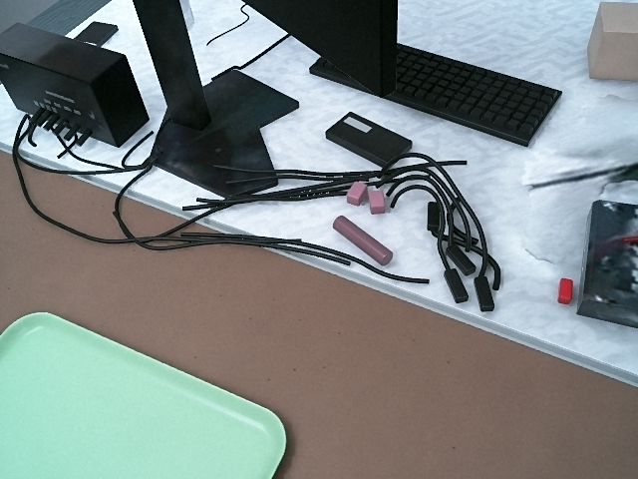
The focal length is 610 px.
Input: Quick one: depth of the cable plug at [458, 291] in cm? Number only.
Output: 71.8
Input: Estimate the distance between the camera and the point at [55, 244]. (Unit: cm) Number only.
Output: 83.6
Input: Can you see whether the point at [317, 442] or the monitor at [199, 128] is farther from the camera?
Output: monitor at [199, 128]
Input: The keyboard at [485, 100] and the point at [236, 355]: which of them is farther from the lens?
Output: keyboard at [485, 100]
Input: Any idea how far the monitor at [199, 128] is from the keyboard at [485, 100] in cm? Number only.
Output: 44.2
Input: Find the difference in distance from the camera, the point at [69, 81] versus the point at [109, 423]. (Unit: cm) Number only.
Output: 22.8
